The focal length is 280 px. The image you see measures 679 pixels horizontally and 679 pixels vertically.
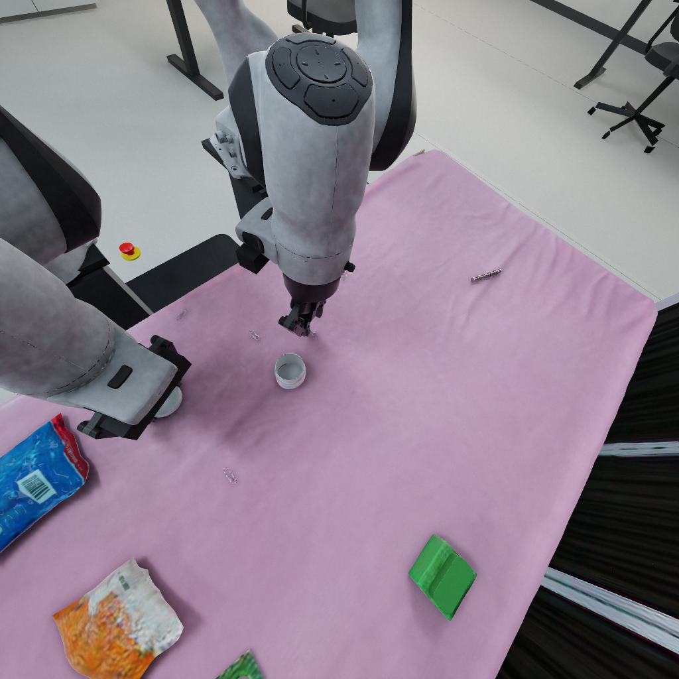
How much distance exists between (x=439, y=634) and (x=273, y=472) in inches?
11.71

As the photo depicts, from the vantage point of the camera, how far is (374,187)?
27.73 inches

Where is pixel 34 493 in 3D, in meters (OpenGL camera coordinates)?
(-0.387, -0.195, -0.354)

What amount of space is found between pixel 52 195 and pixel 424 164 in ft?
2.67

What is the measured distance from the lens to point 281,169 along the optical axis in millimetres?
202

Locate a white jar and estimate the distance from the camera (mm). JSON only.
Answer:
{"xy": [294, 366], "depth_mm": 485}

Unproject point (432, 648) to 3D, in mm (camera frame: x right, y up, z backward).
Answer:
(118, -393, -354)

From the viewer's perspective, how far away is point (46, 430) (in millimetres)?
392

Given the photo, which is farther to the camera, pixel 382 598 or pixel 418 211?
pixel 418 211

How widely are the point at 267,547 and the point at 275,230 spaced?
15.90 inches

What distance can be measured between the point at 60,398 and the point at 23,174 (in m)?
0.17

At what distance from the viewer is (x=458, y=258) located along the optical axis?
64.1cm

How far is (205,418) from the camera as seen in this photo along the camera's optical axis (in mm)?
437

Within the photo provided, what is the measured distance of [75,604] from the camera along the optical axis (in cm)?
32.4

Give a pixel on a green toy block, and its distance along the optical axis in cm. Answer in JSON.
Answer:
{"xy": [439, 566], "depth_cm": 36.0}

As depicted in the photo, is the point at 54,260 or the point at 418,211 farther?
the point at 418,211

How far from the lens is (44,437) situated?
0.39m

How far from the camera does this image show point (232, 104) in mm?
235

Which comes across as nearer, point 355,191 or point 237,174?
point 355,191
